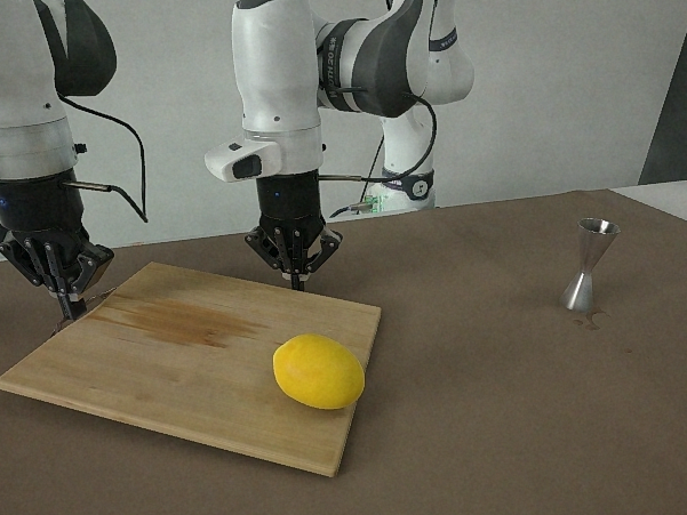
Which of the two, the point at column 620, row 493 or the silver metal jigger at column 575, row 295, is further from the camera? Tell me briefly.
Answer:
I think the silver metal jigger at column 575, row 295.
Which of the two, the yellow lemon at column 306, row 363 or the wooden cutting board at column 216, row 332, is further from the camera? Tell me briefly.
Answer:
I think the wooden cutting board.
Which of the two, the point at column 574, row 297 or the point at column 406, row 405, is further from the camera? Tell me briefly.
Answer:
I think the point at column 574, row 297.
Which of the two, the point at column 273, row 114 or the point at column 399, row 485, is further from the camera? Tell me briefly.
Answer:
I think the point at column 273, row 114.
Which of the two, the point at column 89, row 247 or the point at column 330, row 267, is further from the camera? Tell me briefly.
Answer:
I think the point at column 330, row 267.
